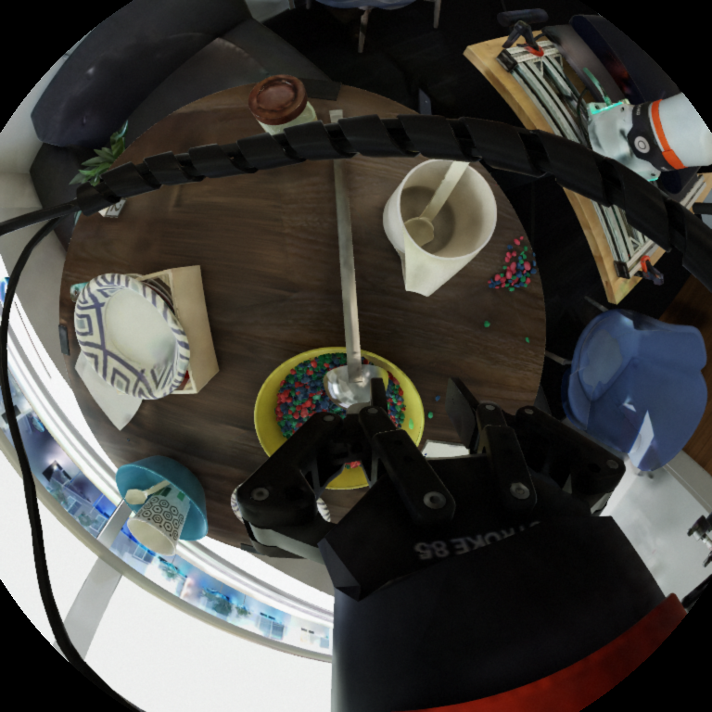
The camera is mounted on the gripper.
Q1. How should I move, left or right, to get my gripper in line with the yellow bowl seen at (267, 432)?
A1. left

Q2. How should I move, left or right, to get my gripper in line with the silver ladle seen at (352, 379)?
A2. left

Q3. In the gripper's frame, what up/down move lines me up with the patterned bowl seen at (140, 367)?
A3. 3.1 cm down

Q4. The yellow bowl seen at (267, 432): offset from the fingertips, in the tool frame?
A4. 13.3 cm left, 10.4 cm down and 10.2 cm forward

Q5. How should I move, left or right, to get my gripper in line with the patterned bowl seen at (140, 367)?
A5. left

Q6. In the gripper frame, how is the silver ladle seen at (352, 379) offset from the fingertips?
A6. 3.9 cm left, 2.8 cm down and 7.8 cm forward

